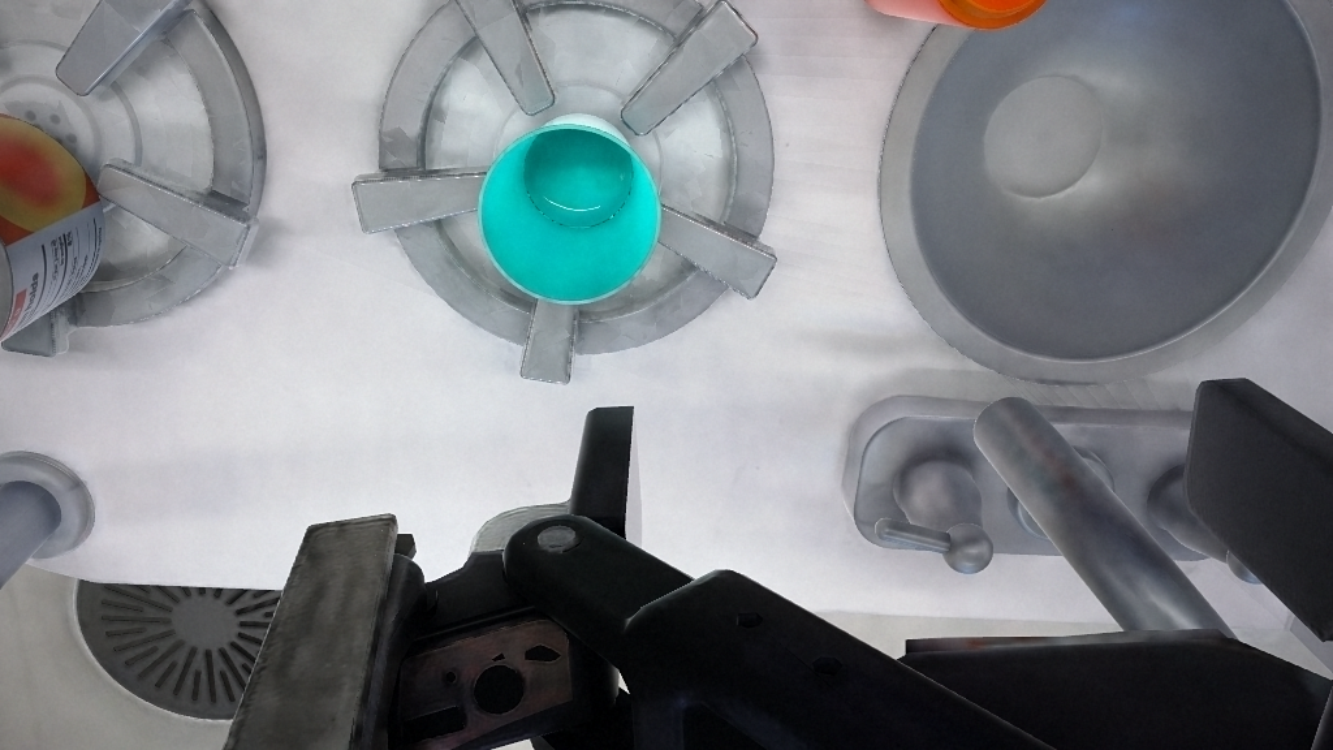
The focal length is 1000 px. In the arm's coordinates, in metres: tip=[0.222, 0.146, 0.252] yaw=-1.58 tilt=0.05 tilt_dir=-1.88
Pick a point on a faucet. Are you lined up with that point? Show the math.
Faucet: at (1150, 586)
Spot straight below the gripper: (754, 194)
Gap right in the image ~ 0.072 m
Gap up in the image ~ -0.063 m
Image right, in the arm's axes = (cos(yaw), sin(yaw)) = (cos(-1.58), sin(-1.58)) = (-0.009, -1.000)
Image up, in the arm's axes = (-sin(yaw), cos(yaw)) = (1.000, -0.009)
Move = gap right * image right + gap up * image up = 0.072 * (-0.009, -1.000) + (-0.063) * (1.000, -0.009) = (-0.064, -0.071) m
New position = tip + move = (0.222, 0.146) + (-0.064, -0.071) = (0.158, 0.075) m
Length of the move = sqrt((-0.064)**2 + (-0.071)**2) = 0.096 m
Lined up (within 0.02 m)? 0.096 >= 0.02, so no
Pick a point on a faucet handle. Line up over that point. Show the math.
Faucet handle: at (934, 503)
Spot straight below the gripper: (754, 194)
Gap right in the image ~ 0.058 m
Gap up in the image ~ -0.105 m
Image right, in the arm's axes = (cos(yaw), sin(yaw)) = (cos(-1.58), sin(-1.58)) = (-0.009, -1.000)
Image up, in the arm's axes = (-sin(yaw), cos(yaw)) = (1.000, -0.009)
Move = gap right * image right + gap up * image up = 0.058 * (-0.009, -1.000) + (-0.105) * (1.000, -0.009) = (-0.106, -0.057) m
New position = tip + move = (0.222, 0.146) + (-0.106, -0.057) = (0.116, 0.089) m
Length of the move = sqrt((-0.106)**2 + (-0.057)**2) = 0.120 m
Lined up already (within 0.02 m)? 0.120 >= 0.02, so no
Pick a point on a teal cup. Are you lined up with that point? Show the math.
Teal cup: at (556, 219)
Spot straight below the gripper: (754, 194)
Gap right in the image ~ -0.066 m
Gap up in the image ~ -0.003 m
Image right, in the arm's axes = (cos(yaw), sin(yaw)) = (cos(-1.58), sin(-1.58)) = (-0.009, -1.000)
Image up, in the arm's axes = (-sin(yaw), cos(yaw)) = (1.000, -0.009)
Move = gap right * image right + gap up * image up = -0.066 * (-0.009, -1.000) + (-0.003) * (1.000, -0.009) = (-0.002, 0.066) m
New position = tip + move = (0.222, 0.146) + (-0.002, 0.066) = (0.220, 0.212) m
Length of the move = sqrt((-0.002)**2 + 0.066**2) = 0.066 m
Lined up (within 0.02 m)? 0.066 >= 0.02, so no
